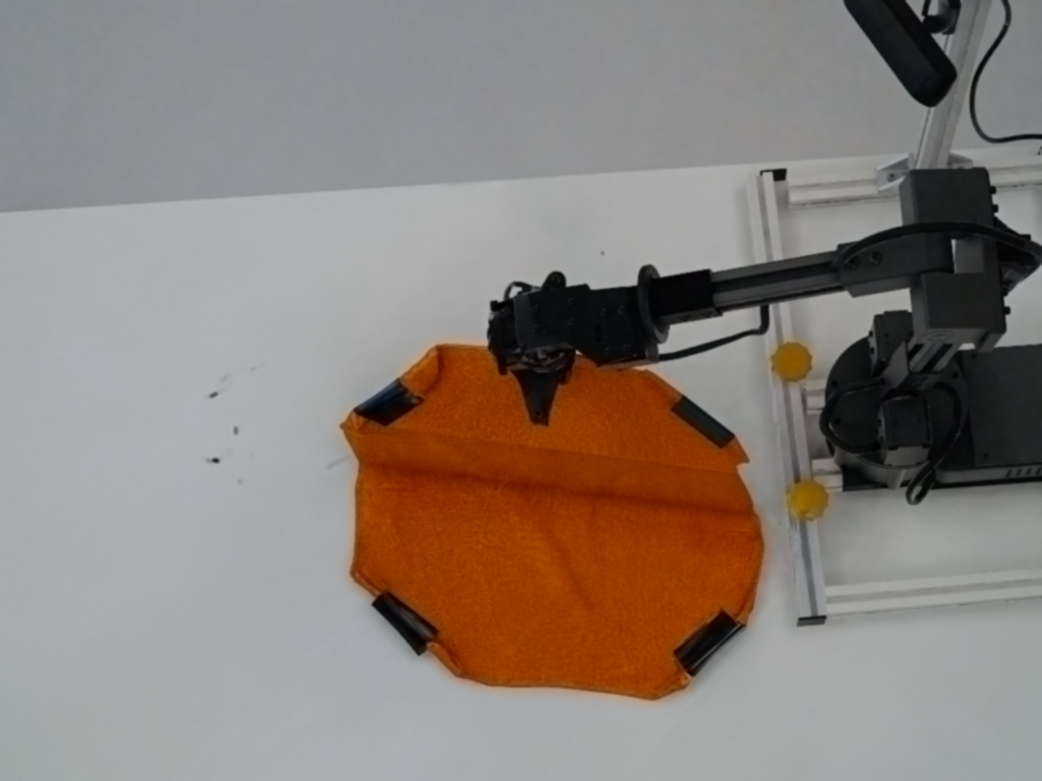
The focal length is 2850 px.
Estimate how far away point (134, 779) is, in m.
2.01
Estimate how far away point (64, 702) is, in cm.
202.7
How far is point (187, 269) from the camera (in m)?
2.13
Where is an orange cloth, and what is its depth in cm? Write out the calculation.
Location: (523, 524)
Edge pixels: (355, 504), (763, 540)
Size in the image = sqrt((763 - 355)**2 + (540 - 504)**2) = 410 px
True size ~ 29.5 cm
Depth = focal length * true size / size in the image = 2850 * 29.5 / 410 = 205.1 cm
